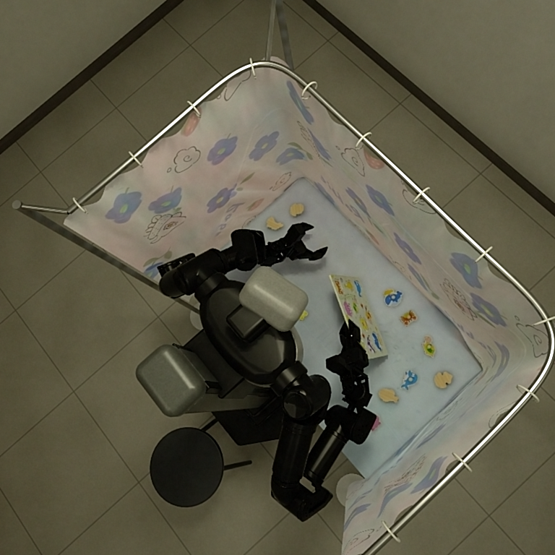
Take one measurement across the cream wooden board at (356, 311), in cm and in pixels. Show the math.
Actual span ≈ 30.2 cm
Opposite edges: (343, 275), (374, 357)
Apparent span = √((374 − 343)² + (357 − 275)²) = 88 px
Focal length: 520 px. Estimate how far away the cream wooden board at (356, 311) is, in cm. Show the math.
Distance = focal length × actual span ÷ apparent span = 520 × 30.2 ÷ 88 = 178.5 cm
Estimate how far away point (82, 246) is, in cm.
148.2
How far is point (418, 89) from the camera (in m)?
2.825
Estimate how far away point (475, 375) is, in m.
1.820
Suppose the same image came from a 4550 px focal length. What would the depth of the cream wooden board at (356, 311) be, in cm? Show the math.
Distance = focal length × actual span ÷ apparent span = 4550 × 30.2 ÷ 88 = 1561.5 cm
